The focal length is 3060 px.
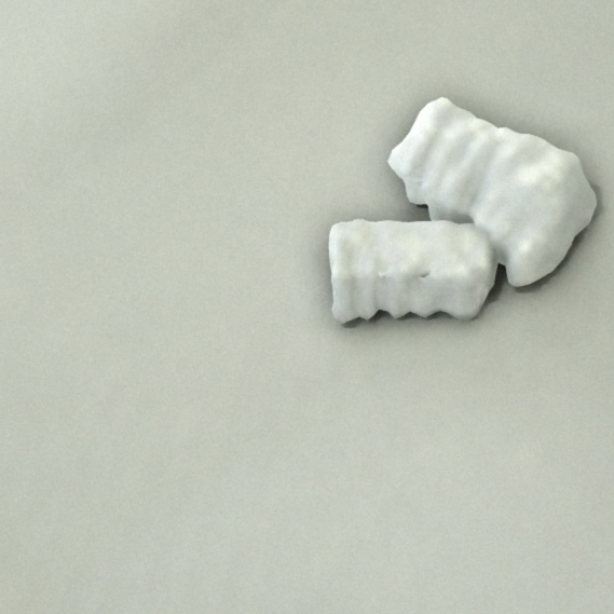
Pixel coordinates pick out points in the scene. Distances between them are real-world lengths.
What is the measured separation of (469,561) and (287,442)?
0.100 ft

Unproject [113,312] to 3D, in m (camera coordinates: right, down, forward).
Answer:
(-0.026, 0.001, 0.419)

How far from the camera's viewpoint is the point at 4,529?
0.401m

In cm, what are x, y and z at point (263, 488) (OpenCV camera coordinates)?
(-0.6, 2.4, 40.1)

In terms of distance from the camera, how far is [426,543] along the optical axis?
1.293ft

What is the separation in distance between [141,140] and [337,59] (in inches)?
1.20

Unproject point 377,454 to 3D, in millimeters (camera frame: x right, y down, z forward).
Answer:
(9, 19, 402)

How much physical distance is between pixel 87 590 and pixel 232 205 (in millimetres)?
63

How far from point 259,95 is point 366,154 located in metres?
0.019

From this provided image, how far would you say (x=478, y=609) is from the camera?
0.388 meters

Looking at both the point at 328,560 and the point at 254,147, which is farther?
the point at 254,147

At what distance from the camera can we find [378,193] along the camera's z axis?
1.398 feet

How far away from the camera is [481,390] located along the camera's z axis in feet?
1.333

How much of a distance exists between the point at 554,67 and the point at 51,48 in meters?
0.073

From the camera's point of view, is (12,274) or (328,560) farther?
(12,274)

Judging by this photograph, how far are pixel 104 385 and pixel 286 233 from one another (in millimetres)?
34

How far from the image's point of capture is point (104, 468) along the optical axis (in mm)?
405

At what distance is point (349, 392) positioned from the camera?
408 mm

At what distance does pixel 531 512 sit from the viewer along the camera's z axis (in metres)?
0.395

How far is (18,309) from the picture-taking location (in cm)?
42.1

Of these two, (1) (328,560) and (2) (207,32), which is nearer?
(1) (328,560)
